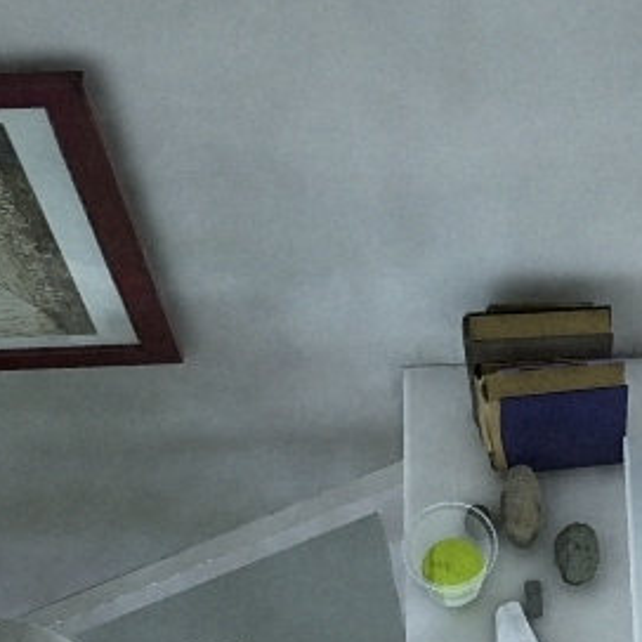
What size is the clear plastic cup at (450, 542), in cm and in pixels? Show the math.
Real size ≈ 9.7 cm
Edge pixels: (427, 587), (471, 505)
Size in the image = √((471 − 427)² + (587 − 505)²) = 93 px
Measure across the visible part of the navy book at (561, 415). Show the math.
Real size ≈ 14.9 cm
Edge pixels: (481, 424), (627, 409)
Size in the image = √((627 − 481)² + (424 − 409)²) = 147 px
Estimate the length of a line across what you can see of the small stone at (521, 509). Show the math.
Real size ≈ 8.9 cm
Edge pixels: (521, 464), (521, 549)
Size in the image = 549 − 464 = 85 px
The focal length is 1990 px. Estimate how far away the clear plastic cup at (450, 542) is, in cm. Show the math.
Depth = focal length × real size / size in the image = 1990 × 9.7 / 93 = 207.6 cm
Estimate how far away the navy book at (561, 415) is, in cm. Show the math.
Depth = focal length × real size / size in the image = 1990 × 14.9 / 147 = 201.7 cm
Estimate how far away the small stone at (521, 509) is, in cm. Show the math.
Depth = focal length × real size / size in the image = 1990 × 8.9 / 85 = 208.4 cm
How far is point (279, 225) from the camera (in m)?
1.91
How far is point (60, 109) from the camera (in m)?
1.66
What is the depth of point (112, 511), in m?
2.57
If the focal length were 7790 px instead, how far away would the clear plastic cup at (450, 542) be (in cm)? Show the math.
Depth = focal length × real size / size in the image = 7790 × 9.7 / 93 = 812.5 cm
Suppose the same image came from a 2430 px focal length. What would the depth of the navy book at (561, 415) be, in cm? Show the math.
Depth = focal length × real size / size in the image = 2430 × 14.9 / 147 = 246.3 cm
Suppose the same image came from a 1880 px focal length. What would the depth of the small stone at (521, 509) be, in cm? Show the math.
Depth = focal length × real size / size in the image = 1880 × 8.9 / 85 = 196.8 cm
